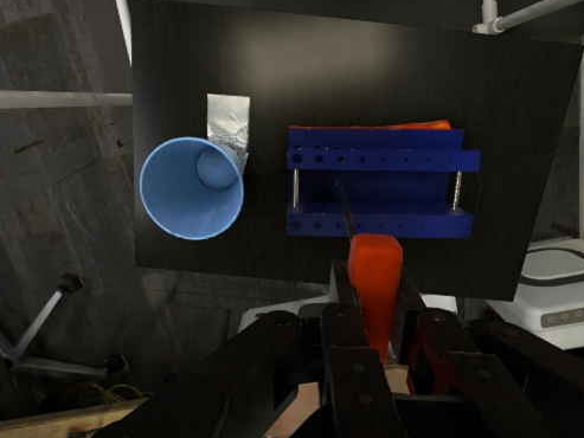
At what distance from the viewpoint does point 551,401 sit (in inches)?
3.67

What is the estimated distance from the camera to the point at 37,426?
90.6 centimetres

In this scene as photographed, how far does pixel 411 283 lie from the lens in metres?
0.14

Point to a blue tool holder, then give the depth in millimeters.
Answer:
(399, 175), 460 millimeters

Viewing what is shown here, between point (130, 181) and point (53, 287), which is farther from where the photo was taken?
point (53, 287)

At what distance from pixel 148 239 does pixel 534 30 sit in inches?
55.92

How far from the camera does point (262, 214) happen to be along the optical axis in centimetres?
47.8

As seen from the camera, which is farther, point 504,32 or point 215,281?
point 215,281

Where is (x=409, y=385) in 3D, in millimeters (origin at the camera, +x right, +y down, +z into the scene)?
(36, 51, 118)

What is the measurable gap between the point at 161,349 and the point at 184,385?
172.6 centimetres

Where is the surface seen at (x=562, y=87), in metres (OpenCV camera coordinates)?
(0.302, -0.148, 0.430)

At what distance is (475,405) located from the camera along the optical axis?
0.244 feet

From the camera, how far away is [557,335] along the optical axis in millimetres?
1122

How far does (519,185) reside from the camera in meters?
0.46

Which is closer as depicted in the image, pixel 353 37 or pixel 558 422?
pixel 558 422

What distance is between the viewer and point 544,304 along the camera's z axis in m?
1.10

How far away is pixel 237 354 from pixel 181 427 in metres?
0.02

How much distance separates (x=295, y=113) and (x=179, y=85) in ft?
0.44

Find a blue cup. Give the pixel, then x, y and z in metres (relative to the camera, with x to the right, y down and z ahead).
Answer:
(179, 174), at (-0.120, -0.047, 0.412)
